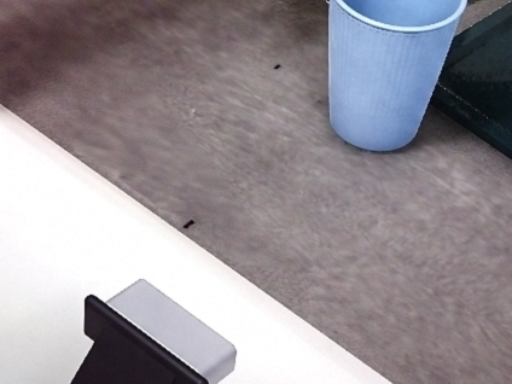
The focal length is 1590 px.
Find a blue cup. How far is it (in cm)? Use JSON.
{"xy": [372, 77], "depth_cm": 93.2}
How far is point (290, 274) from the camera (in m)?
0.891
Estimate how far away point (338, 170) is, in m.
0.963
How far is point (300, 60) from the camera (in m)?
1.036
